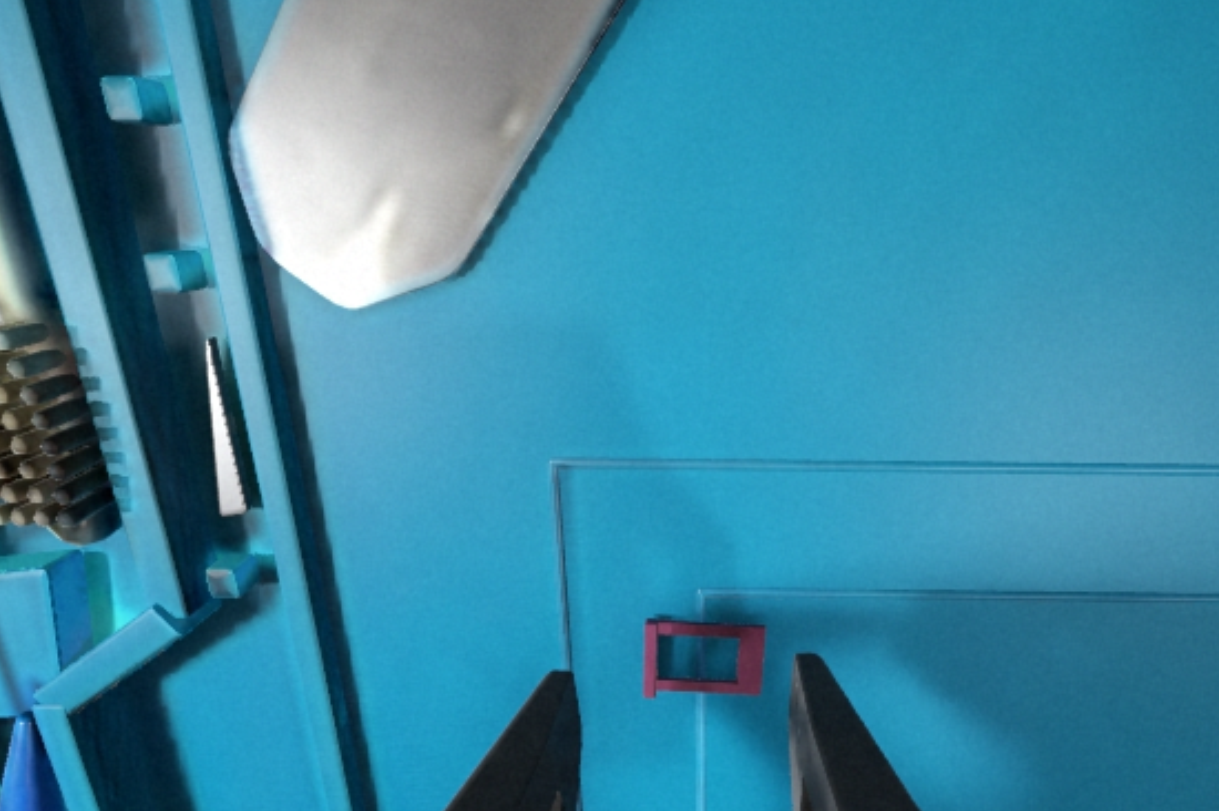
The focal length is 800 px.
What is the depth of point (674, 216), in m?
0.104
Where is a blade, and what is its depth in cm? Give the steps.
Location: (229, 450)
Opposite edges: (220, 357), (236, 513)
Size in pixels = sqrt((236 - 220)^2 + (513 - 357)^2) = 157 px
Actual size ≈ 2.2 cm
Distance = focal length * actual size / size in pixels = 800 * 2.2 / 157 = 11.2 cm
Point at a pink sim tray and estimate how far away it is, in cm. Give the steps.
Location: (750, 632)
Opposite edges: (645, 657), (762, 663)
Size in pixels = sqrt((762 - 645)^2 + (663 - 657)^2) = 117 px
Actual size ≈ 1.8 cm
Distance = focal length * actual size / size in pixels = 800 * 1.8 / 117 = 12.3 cm
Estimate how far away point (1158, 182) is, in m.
0.102
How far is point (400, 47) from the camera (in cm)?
9.5
